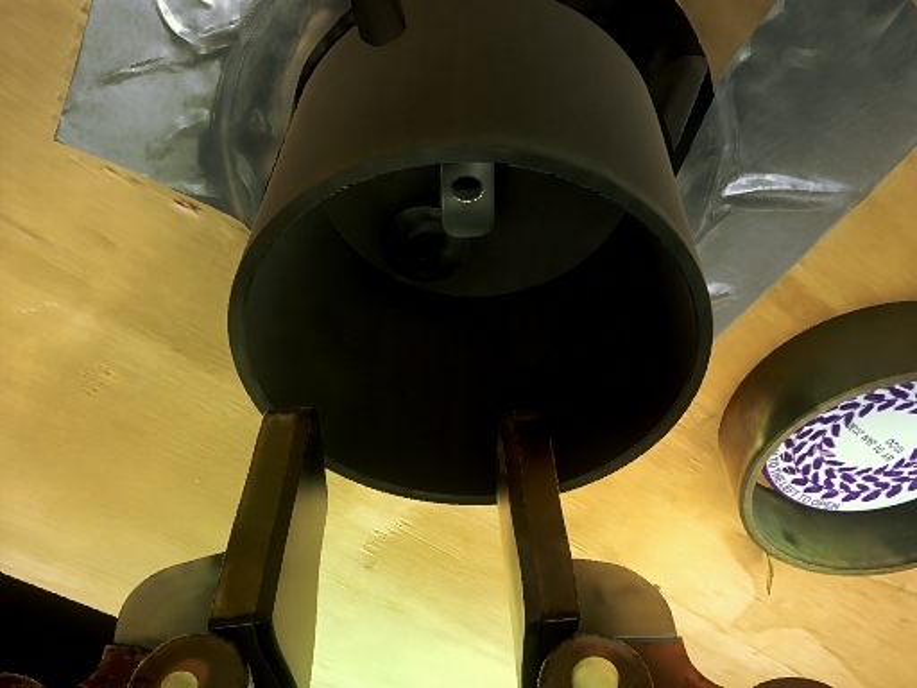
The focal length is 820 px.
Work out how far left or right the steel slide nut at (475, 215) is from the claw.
1.1cm right.
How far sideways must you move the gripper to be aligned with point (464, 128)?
0.8cm right.
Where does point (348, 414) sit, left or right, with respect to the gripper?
Left.
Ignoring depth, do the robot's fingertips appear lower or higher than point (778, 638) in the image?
Higher.
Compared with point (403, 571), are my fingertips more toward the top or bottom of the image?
Top.
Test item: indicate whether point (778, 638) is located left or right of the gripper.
Right.
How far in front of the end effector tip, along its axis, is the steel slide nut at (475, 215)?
7.0cm.
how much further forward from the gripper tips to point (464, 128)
1.8cm.
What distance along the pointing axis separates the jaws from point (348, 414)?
3.0cm.
